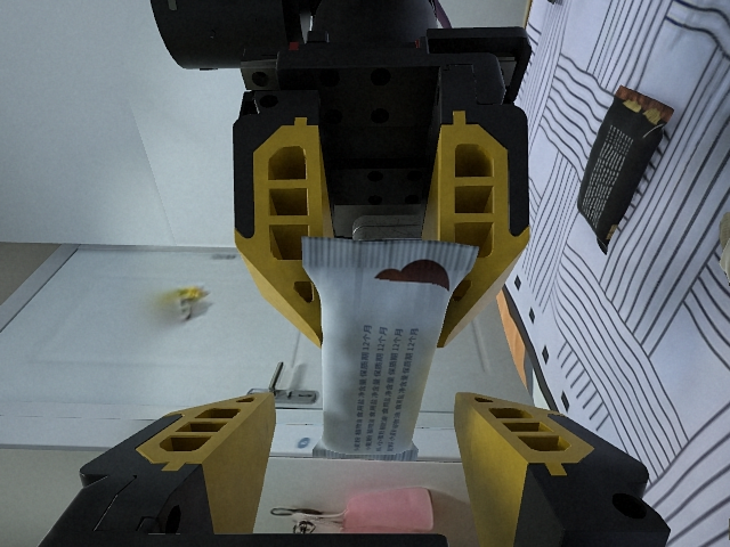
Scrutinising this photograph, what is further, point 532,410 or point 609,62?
point 609,62

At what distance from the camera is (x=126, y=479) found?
0.278ft

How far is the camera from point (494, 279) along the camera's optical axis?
4.60 inches

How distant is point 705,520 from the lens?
23.5cm

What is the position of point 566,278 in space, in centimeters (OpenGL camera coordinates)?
(18.9, -0.5, -39.5)

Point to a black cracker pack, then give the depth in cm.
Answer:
[626, 141], 28.5 cm

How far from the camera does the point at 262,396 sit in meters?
0.146

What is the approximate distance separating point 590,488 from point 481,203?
78 mm

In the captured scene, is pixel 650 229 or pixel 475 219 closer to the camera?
pixel 475 219

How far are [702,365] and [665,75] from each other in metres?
0.182

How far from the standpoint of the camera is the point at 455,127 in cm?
12.3

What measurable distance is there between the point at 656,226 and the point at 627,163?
0.047m

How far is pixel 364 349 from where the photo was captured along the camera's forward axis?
0.115m

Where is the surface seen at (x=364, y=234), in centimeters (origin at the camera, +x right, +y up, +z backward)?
(0.0, 1.9, -20.4)

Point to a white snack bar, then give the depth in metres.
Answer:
(361, 402), 0.132 metres

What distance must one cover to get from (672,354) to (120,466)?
0.300 m

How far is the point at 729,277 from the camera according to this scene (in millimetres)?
181

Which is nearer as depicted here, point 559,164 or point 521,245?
point 521,245

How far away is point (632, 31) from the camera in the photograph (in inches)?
11.81
